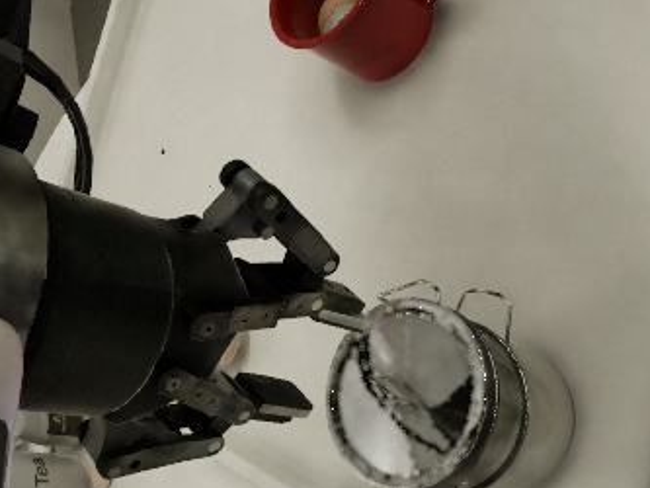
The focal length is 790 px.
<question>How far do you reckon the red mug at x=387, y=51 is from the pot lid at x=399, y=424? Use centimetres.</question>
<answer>I get 27.2 cm.</answer>
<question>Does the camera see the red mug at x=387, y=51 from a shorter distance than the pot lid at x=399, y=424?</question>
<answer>no</answer>
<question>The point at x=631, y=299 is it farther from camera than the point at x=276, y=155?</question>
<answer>no</answer>
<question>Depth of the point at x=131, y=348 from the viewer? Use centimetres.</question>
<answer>It's 23.9 cm away.</answer>
